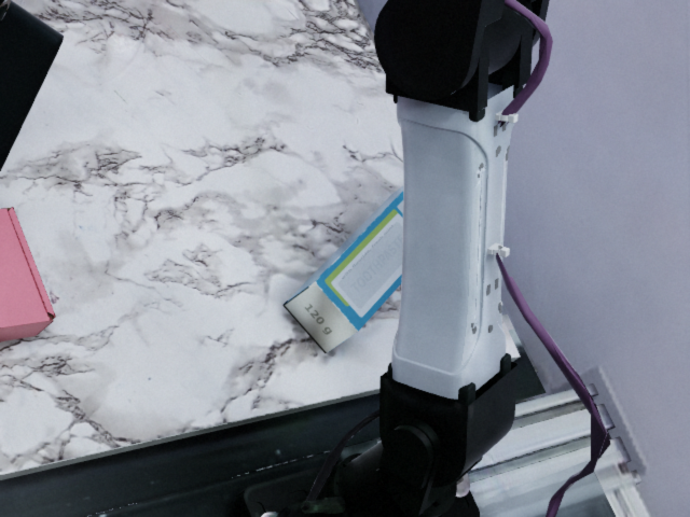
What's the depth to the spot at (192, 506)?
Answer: 114 cm.
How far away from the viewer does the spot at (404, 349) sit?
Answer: 111 cm.
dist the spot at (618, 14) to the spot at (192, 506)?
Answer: 54 cm.
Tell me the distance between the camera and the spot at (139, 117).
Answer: 128 cm.
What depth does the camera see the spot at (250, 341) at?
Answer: 125 cm.
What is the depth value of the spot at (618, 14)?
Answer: 140 cm.
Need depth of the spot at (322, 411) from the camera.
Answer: 128 cm.
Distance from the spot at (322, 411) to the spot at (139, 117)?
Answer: 25 cm.
